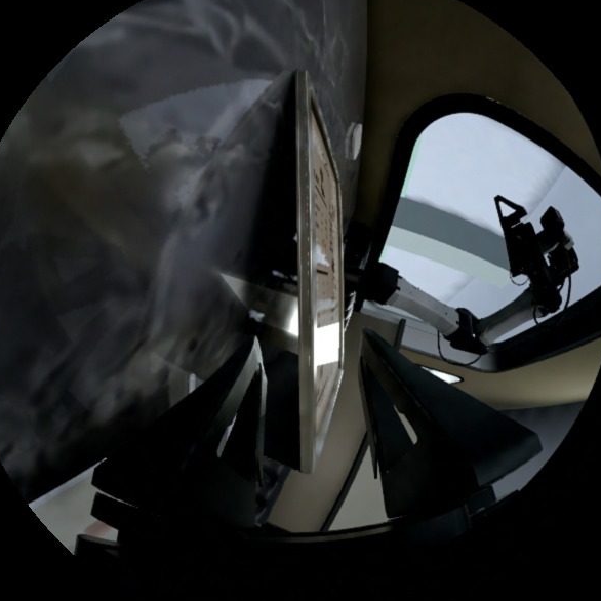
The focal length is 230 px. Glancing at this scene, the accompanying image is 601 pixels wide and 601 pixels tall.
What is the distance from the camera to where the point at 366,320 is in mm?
1327

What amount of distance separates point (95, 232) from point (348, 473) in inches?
53.54

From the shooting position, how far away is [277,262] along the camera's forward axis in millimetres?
223

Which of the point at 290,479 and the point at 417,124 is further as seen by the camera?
the point at 290,479

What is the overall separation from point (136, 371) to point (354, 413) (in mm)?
1234

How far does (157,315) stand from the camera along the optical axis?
9.5cm

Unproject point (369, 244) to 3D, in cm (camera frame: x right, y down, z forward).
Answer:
(21.7, -17.5, 69.9)

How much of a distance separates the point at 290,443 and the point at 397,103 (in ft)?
1.968

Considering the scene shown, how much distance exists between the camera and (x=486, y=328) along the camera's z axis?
1.469 ft

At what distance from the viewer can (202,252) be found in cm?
11.5

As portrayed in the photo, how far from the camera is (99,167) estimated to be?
4.6cm

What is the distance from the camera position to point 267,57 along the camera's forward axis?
3.37 inches

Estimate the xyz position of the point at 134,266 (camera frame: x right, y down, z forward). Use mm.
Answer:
(-65, -14, 76)

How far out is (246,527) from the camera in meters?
0.053

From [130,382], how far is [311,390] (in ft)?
0.319

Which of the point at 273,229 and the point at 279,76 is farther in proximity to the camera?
the point at 273,229

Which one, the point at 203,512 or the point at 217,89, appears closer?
the point at 203,512
